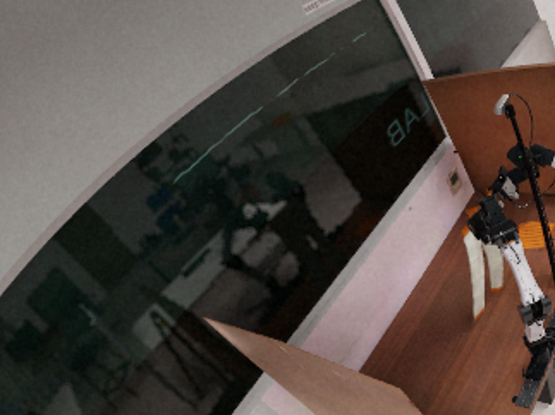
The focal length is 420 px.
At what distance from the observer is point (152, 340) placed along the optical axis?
1.277m

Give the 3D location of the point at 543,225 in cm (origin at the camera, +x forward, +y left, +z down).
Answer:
(117.0, -86.1, 2.8)

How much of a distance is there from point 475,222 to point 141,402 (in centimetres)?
123.2

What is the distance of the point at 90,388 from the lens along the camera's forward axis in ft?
3.748

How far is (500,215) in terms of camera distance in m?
1.073

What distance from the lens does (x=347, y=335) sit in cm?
170.2

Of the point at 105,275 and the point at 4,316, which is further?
the point at 105,275

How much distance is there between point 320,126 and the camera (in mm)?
1707

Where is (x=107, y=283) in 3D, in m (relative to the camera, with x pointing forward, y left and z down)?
(1.208, 0.530, 0.214)

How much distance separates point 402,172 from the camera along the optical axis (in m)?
2.006

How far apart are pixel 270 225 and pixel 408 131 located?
95.0 cm

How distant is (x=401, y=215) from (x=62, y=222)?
4.742ft

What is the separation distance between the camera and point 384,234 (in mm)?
1852

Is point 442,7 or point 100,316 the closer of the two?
point 100,316

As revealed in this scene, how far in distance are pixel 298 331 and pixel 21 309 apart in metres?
1.034

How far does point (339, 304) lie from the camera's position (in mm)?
1678

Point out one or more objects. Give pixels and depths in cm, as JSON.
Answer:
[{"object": "jogging trousers", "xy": [495, 252], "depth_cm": 146.2}]

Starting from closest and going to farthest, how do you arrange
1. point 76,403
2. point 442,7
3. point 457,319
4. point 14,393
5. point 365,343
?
point 14,393 → point 76,403 → point 457,319 → point 365,343 → point 442,7
